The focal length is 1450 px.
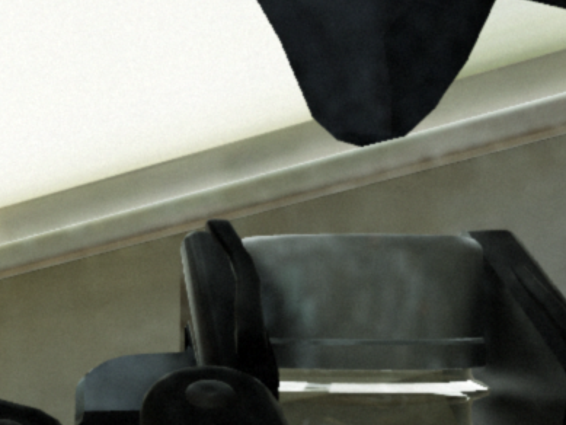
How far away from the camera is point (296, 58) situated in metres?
0.477

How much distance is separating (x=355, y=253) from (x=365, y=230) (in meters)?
1.025

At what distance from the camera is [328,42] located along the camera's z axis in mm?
457

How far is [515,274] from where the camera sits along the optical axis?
6.24 inches

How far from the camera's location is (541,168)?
1.129 meters

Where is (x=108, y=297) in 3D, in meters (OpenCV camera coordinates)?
(-0.151, 0.074, 1.253)

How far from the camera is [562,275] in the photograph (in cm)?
112.4

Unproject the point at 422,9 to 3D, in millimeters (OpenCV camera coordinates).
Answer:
(39, -57, 413)

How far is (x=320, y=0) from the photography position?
17.79 inches

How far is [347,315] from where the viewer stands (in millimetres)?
152

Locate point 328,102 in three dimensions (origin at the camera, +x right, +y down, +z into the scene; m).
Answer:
(0.014, -0.035, 0.469)

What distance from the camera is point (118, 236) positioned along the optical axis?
117.5cm

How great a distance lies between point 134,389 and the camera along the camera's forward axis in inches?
5.38
